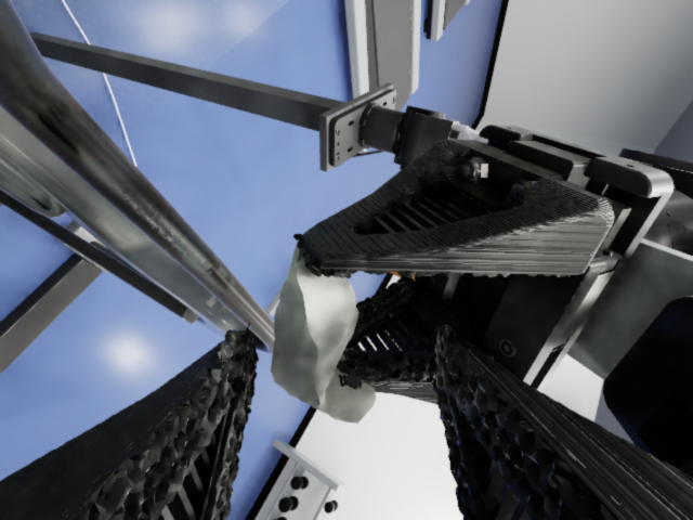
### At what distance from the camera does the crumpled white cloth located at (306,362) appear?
Somewhere near 0.089 meters.

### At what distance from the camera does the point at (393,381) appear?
Somewhere near 0.116 meters.

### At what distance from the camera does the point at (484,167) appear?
Somewhere near 0.118 meters.

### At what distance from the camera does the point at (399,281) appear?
Somewhere near 0.167 meters.

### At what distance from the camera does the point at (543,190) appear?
Somewhere near 0.098 meters.

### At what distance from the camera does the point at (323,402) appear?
Somewhere near 0.097 meters.

